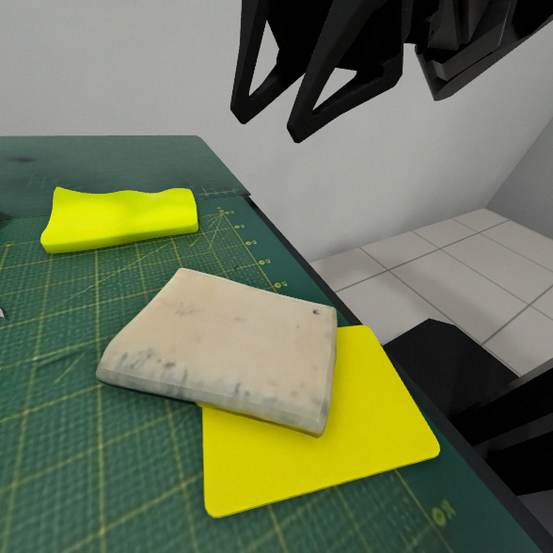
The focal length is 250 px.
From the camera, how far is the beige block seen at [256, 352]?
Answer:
That's 11.9 centimeters.
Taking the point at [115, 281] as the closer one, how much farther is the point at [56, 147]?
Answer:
I'd say 13.9 centimeters.
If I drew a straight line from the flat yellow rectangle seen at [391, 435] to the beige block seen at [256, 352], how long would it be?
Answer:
Somewhere around 6.8 centimeters.
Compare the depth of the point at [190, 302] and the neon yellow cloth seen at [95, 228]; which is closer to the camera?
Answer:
The point at [190, 302] is the nearer one.
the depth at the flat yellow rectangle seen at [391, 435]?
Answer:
The camera is 11.0 centimeters from the flat yellow rectangle seen at [391, 435].
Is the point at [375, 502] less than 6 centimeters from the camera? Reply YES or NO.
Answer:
NO
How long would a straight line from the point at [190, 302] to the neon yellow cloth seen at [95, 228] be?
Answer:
About 10.3 centimeters, straight-line.
